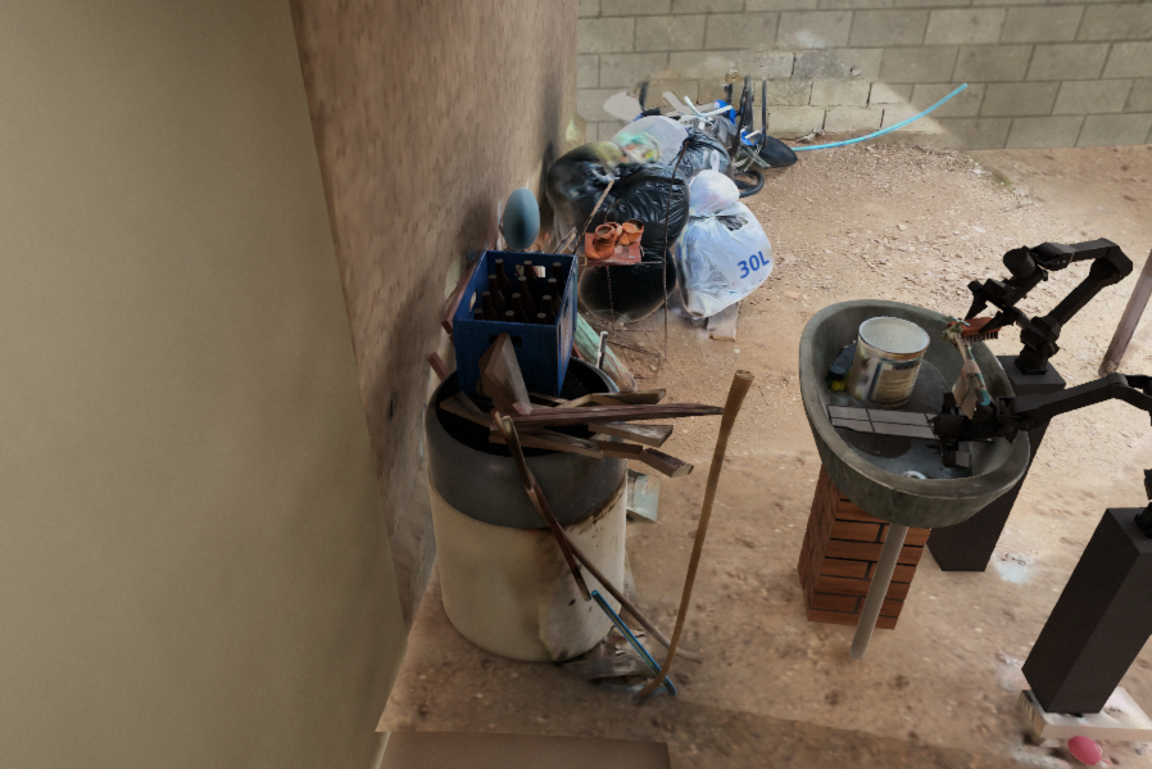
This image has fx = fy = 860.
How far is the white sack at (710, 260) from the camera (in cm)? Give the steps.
Physical span ≈ 44.8 cm
Opposite edges: (677, 277), (765, 233)
Apparent span = sqrt((765 - 677)^2 + (277 - 233)^2) = 98 px
Depth = focal length * physical span / apparent span = 860 * 44.8 / 98 = 393.1 cm
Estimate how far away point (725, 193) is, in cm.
406.0
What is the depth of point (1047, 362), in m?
2.507
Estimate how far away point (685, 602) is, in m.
2.238
